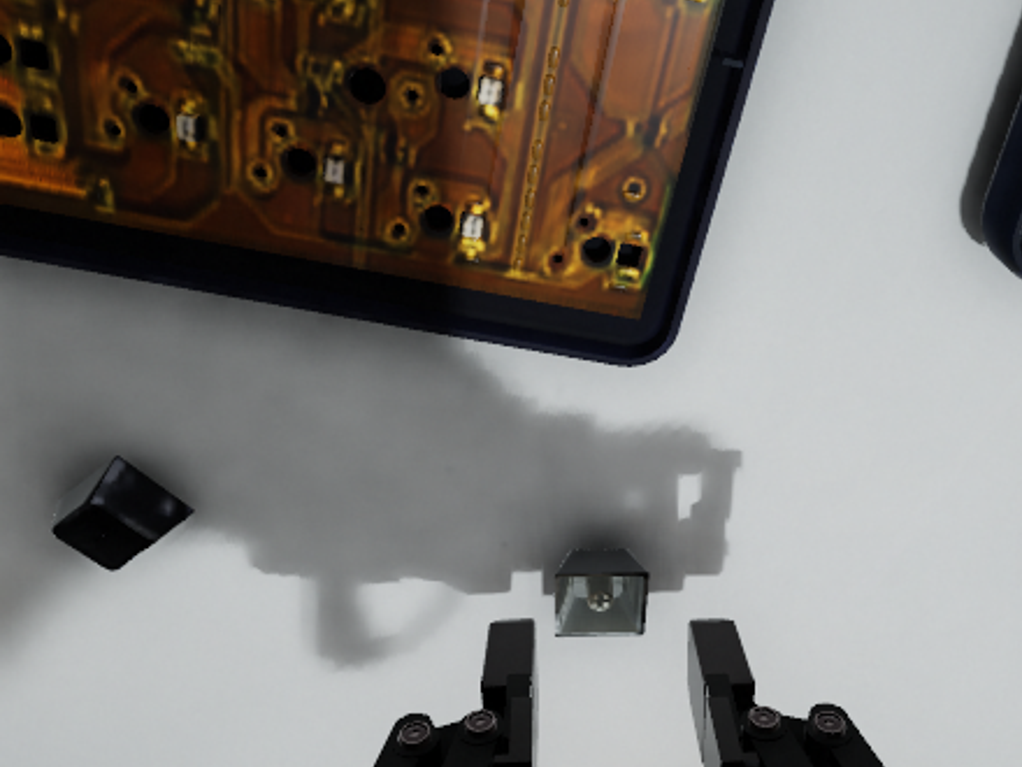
the loose keycap at (621, 579) est. width	1.8 cm.
